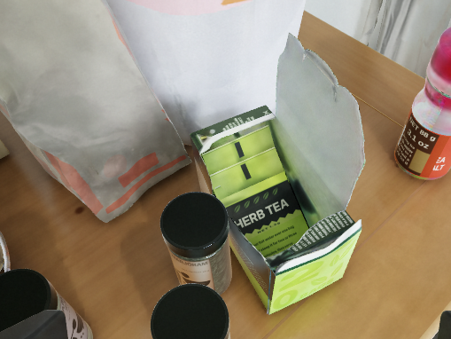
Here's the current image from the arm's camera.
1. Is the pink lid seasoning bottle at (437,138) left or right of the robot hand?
Right!
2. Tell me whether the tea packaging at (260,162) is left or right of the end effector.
Right.
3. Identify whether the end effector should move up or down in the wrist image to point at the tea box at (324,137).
Head up to aim at the tea box at (324,137).
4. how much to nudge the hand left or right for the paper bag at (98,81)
10 cm to the left, roughly.
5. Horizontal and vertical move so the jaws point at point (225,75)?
2 cm to the left and 5 cm up should do it.
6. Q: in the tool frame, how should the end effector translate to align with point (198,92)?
The offset is 4 cm to the left and 4 cm up.
